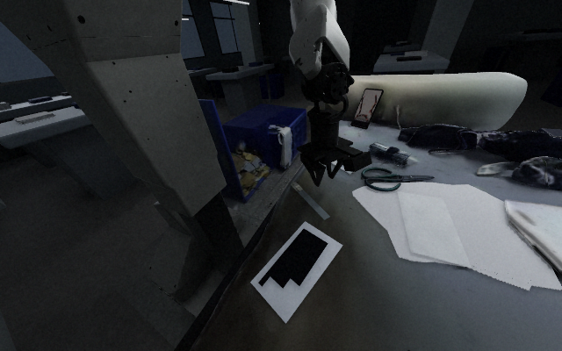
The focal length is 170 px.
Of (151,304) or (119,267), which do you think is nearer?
(151,304)

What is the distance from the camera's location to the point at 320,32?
10.97 inches

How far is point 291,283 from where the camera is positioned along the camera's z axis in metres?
0.283

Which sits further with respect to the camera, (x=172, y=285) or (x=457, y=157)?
(x=172, y=285)

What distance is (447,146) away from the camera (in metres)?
0.540

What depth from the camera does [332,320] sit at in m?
0.243

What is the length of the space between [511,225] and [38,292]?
7.457 ft

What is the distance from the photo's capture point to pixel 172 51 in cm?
36.6

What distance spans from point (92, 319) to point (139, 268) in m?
0.290

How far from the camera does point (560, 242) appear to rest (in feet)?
0.934

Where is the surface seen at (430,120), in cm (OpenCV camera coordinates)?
(55.6, -20.4, 63.3)

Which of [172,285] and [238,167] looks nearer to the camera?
[172,285]

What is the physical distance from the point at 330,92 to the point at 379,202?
27.8 cm

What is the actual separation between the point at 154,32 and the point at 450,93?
0.844 meters

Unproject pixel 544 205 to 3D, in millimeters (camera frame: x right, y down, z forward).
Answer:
(530, 61, 342)

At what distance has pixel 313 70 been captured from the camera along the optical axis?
26.9cm

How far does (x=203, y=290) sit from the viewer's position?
0.812 m
